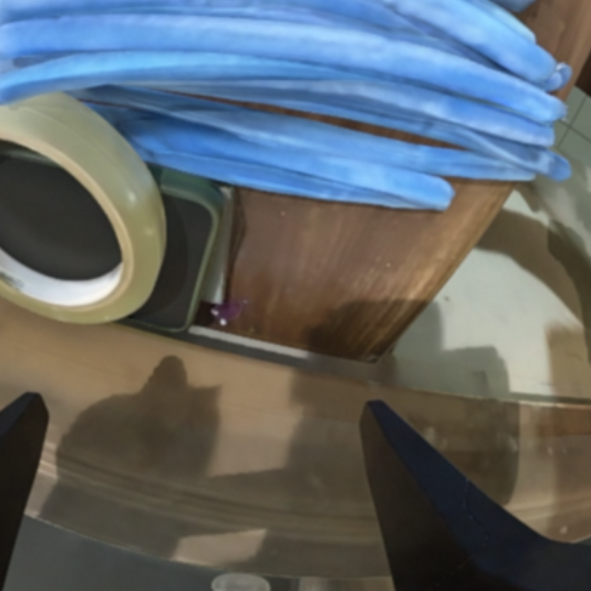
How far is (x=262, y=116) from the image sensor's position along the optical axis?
96 mm

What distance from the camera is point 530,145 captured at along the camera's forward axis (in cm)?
9.6

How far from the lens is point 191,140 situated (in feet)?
0.325

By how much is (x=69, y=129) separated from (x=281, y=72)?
0.177 feet

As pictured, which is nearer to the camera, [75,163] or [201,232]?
[75,163]

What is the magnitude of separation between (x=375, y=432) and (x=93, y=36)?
11.2cm

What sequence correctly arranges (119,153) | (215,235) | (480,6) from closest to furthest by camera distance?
(480,6)
(119,153)
(215,235)

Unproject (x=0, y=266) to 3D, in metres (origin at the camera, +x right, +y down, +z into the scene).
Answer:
(-0.121, -0.009, 0.125)

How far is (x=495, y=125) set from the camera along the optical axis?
0.286 feet

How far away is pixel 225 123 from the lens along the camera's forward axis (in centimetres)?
9.6

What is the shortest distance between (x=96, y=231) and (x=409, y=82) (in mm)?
111

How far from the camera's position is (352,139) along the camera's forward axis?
10.0cm

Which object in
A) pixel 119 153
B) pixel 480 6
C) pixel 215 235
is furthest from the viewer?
pixel 215 235

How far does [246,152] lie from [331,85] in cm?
3.3

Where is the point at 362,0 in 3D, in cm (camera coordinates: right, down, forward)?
(1.7, -6.3, 6.5)

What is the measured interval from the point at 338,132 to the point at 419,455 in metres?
0.084

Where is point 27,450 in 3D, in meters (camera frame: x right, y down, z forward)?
(-0.065, 0.041, 0.074)

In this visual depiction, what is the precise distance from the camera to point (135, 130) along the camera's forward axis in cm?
9.6

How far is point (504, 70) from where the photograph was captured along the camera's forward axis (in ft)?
0.250

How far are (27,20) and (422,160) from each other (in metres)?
0.112

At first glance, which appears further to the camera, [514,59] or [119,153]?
[119,153]

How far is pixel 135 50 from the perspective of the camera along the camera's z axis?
2.65 inches

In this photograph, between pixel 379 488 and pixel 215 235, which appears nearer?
pixel 379 488
